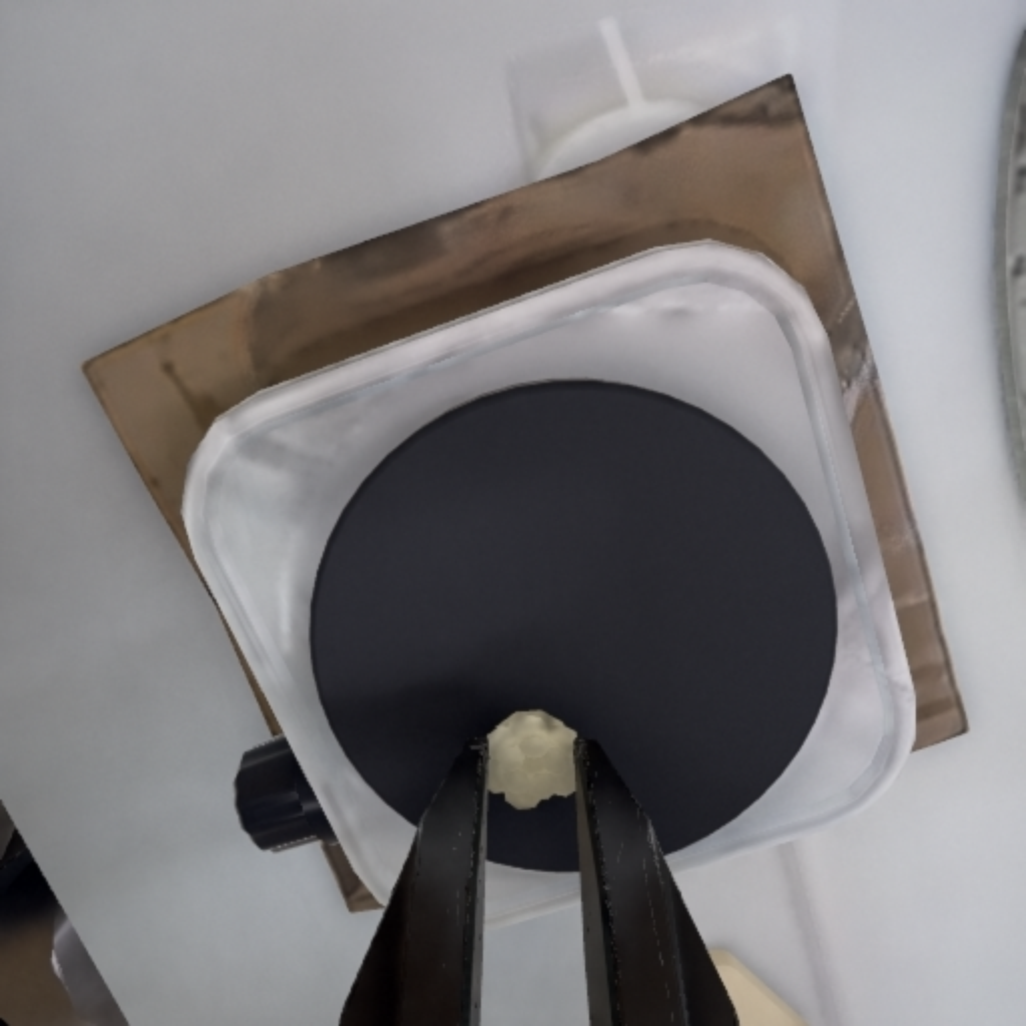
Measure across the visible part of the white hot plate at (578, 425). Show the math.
Physical size ≈ 13.3 cm
Edge pixels: (248, 662), (871, 511)
Size in the image = √((871 − 248)² + (662 − 511)²) = 641 px
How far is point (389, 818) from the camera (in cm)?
15.7
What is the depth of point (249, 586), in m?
0.143
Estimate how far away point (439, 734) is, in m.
0.138
